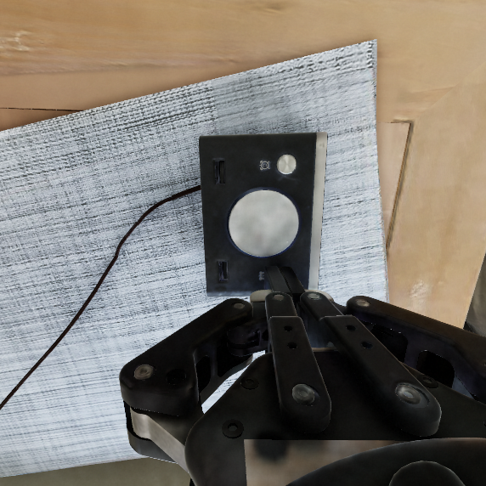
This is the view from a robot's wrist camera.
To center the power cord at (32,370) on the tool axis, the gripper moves 19.2 centimetres left and 10.1 centimetres down.
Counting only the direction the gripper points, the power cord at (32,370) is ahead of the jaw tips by 4.3 centimetres.
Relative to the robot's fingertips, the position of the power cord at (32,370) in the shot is lower.
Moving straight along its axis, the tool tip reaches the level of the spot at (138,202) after 7.3 centimetres.
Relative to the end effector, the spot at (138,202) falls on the left.
